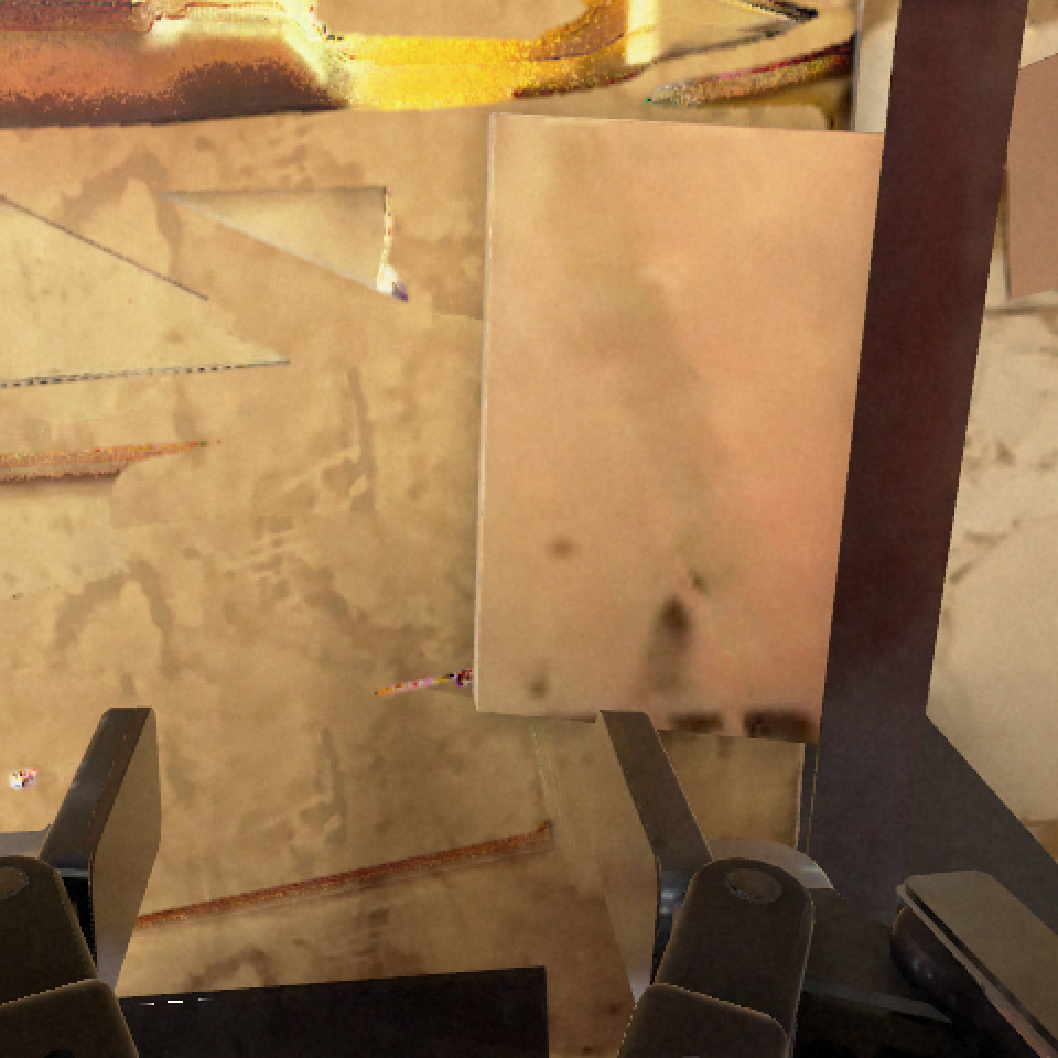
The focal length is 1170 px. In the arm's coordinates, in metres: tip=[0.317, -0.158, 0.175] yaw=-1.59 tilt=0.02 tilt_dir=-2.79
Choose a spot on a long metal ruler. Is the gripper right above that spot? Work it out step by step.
Long metal ruler: at (957, 69)
Where the gripper would land: (373, 474)
Gap right in the image ≈ 0.122 m
Gap up in the image ≈ 0.092 m
Image right, in the arm's axes = (cos(yaw), sin(yaw)) = (cos(-1.59), sin(-1.59)) = (-0.019, -1.000)
Image up, in the arm's axes = (-sin(yaw), cos(yaw)) = (1.000, -0.019)
Move = gap right · image right + gap up · image up = 0.122 · (-0.019, -1.000) + 0.092 · (1.000, -0.019) = (0.090, -0.124) m
New position = tip + move = (0.317, -0.158) + (0.090, -0.124) = (0.407, -0.282) m
Distance to move = √(0.090² + (-0.124)²) = 0.153 m
Lined up (within 0.02 m)? 0.153 ≥ 0.02, so no
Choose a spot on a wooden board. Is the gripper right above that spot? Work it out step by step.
Wooden board: at (710, 618)
Where the gripper would land: (373, 474)
Gap right in the image ≈ 0.084 m
Gap up in the image ≈ -0.033 m
Image right, in the arm's axes = (cos(yaw), sin(yaw)) = (cos(-1.59), sin(-1.59)) = (-0.019, -1.000)
Image up, in the arm's axes = (-sin(yaw), cos(yaw)) = (1.000, -0.019)
Move = gap right · image right + gap up · image up = 0.084 · (-0.019, -1.000) + (-0.033) · (1.000, -0.019) = (-0.035, -0.083) m
New position = tip + move = (0.317, -0.158) + (-0.035, -0.083) = (0.282, -0.241) m
Distance to move = √((-0.035)² + (-0.083)²) = 0.090 m
Lined up (within 0.02 m)? 0.090 ≥ 0.02, so no
